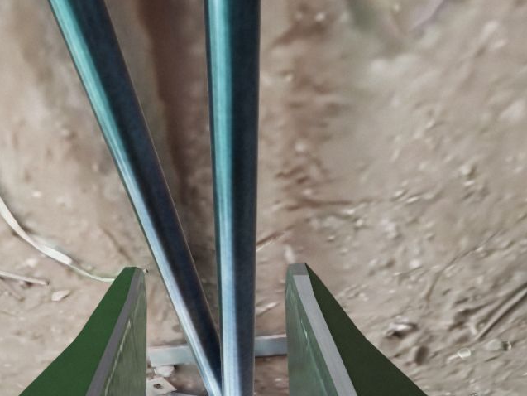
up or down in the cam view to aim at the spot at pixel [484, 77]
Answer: Up
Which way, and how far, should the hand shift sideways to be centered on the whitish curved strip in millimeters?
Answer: 89 millimetres to the left
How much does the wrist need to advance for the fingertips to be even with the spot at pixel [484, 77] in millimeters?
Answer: About 83 millimetres
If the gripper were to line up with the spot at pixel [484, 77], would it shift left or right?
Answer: Right
